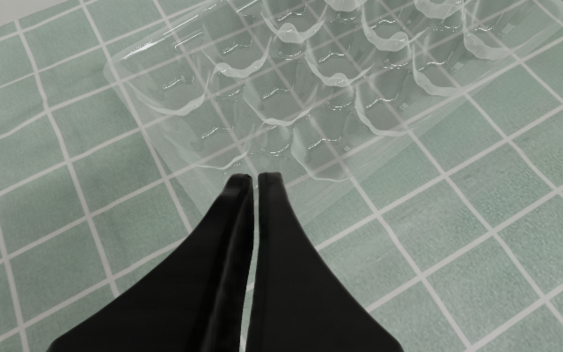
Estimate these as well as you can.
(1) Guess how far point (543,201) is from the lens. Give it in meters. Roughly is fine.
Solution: 0.20 meters, roughly.
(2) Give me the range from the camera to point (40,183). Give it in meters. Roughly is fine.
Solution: 0.21 meters from the camera.
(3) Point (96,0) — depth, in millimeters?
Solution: 262 millimeters.
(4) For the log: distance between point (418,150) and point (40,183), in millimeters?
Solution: approx 223 millimeters
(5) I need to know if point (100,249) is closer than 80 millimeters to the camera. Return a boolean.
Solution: false
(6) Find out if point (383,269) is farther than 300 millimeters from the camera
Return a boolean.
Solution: false
